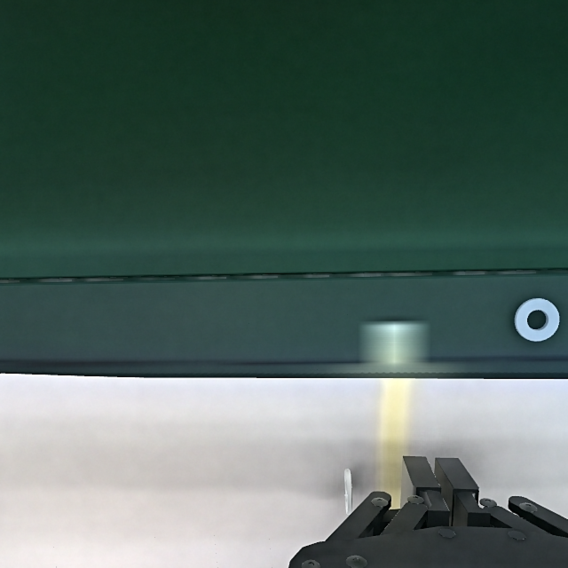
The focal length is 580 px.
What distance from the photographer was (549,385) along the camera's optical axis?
18.9 cm

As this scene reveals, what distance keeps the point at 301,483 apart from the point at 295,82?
0.135m

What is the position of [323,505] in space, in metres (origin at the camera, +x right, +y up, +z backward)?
(0.014, -0.076, -0.200)

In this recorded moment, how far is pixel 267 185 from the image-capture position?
19.6cm

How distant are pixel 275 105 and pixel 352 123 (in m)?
0.026

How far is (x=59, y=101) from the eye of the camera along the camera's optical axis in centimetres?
19.5

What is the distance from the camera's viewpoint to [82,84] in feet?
0.637

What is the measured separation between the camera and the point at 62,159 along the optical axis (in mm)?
197

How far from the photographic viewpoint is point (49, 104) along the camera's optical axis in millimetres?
195

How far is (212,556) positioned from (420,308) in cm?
11.2

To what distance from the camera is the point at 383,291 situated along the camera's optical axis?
0.192 metres

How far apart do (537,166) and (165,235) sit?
0.127m

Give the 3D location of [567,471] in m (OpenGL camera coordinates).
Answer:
(0.095, -0.063, -0.196)

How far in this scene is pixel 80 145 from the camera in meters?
0.197

